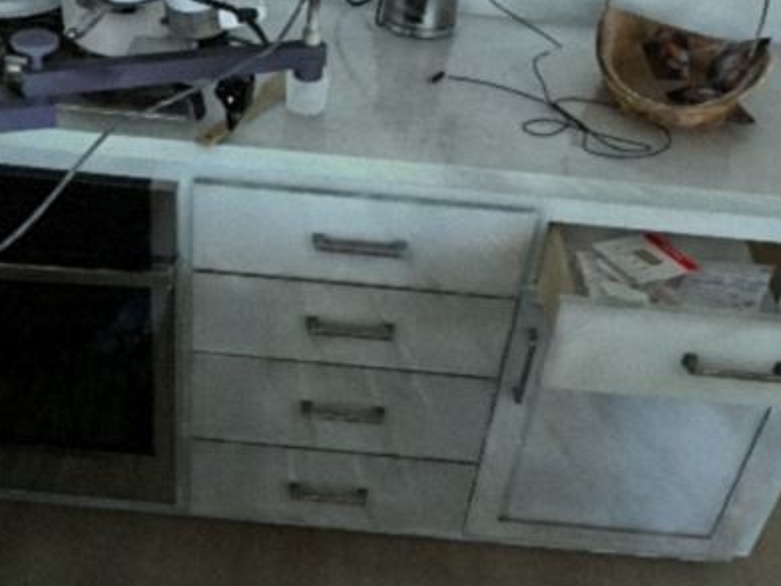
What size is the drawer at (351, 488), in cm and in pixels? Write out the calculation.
Actual size ≈ 52.8 cm
Endpoints: (191, 474), (467, 499)
Size in the image = √((467 − 191)² + (499 − 474)²) = 277 px
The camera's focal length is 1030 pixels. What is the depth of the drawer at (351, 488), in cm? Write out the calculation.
Depth = focal length × actual size ÷ size in the image = 1030 × 52.8 ÷ 277 = 196.3 cm
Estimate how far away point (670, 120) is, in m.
1.662
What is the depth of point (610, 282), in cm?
152.8
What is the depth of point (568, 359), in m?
1.453
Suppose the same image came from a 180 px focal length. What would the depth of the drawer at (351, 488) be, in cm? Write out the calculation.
Depth = focal length × actual size ÷ size in the image = 180 × 52.8 ÷ 277 = 34.3 cm
